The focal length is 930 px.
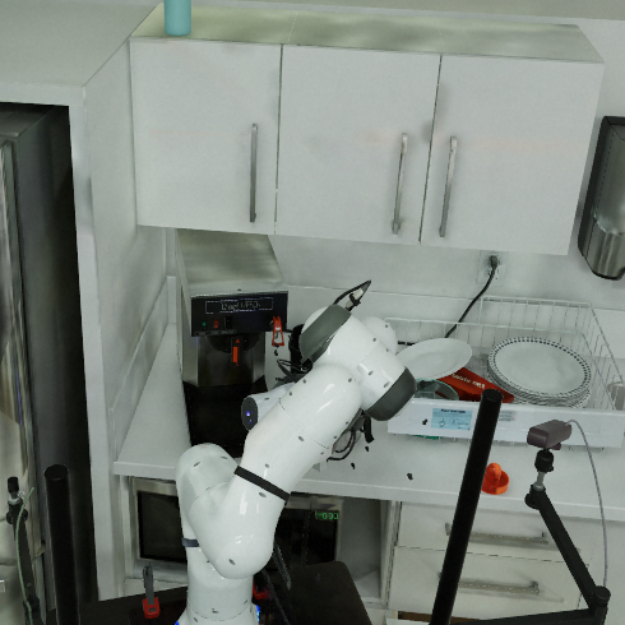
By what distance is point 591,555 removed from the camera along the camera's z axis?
2283 millimetres

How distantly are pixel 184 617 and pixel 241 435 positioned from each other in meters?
0.706

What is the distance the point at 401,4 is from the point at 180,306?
915mm

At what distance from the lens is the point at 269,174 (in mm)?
2132

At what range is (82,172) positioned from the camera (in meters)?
1.796

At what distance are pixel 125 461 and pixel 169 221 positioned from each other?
0.574 m

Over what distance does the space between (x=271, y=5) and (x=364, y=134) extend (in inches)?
17.84

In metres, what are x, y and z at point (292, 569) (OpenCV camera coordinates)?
(-0.042, 0.513, 1.929)

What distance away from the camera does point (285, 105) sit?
204.2 centimetres

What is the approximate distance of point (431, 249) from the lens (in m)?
2.569

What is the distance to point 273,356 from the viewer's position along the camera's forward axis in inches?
102.83

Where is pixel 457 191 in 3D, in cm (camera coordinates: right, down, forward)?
(32.8, -27.7, 212.9)

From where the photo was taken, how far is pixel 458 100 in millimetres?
2015

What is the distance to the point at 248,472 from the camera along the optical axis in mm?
1457

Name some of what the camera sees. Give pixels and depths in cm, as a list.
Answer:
- white dish rack (593, 421): 225.7 cm
- white plate (549, 357): 257.0 cm
- cabinet door (328, 124): 206.0 cm
